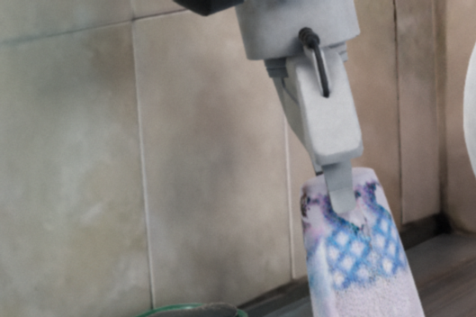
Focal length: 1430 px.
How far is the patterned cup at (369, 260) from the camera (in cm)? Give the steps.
Physical size ≈ 7.6 cm
Opposite edges: (307, 274), (404, 253)
Size in pixels = √((404 - 307)² + (274 - 253)²) = 99 px
Distance from the camera = focal length · physical size / size in pixels = 1430 · 7.6 / 99 = 109.8 cm
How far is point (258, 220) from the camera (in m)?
1.342
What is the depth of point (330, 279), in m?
1.081
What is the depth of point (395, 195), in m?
1.526
